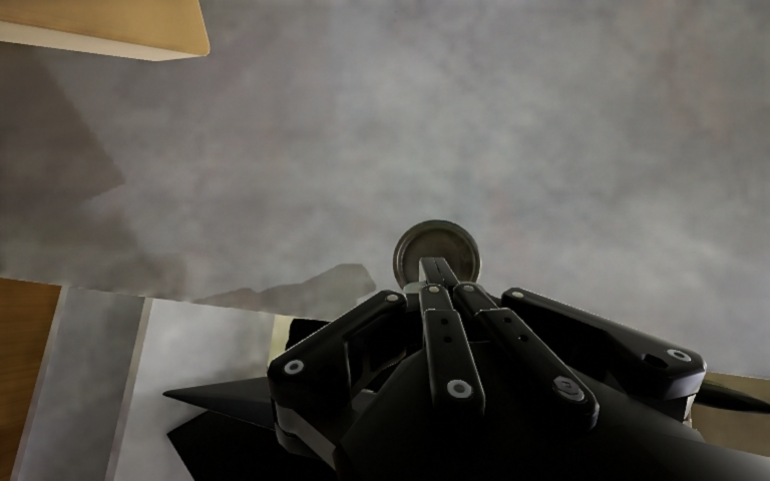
<question>How far forward, along the gripper's axis, is pixel x=35, y=219 from the tips of the jaws?</question>
<answer>~159 millimeters</answer>
<question>To aim at pixel x=123, y=131, where should the TCP go, across and up or down?</question>
<answer>290 millimeters left, 84 millimeters up</answer>
<question>Quick check: fingertips to pixel x=531, y=3, along the approach axis, how far?</question>
<answer>~118 millimeters</answer>
<question>To aim straight at pixel x=531, y=3, how far up or down in the tool frame should the gripper travel?</question>
<answer>177 millimeters up</answer>
<question>Test item: indicate whether pixel x=35, y=219 is located left or right of the gripper.</question>
<answer>left</answer>
<question>Tell me how much farther the gripper must advance to line up with pixel x=123, y=131.</question>
<answer>~180 millimeters</answer>
<question>From the jaws, how far left or right is pixel x=531, y=3?</question>
<answer>94 millimeters right</answer>
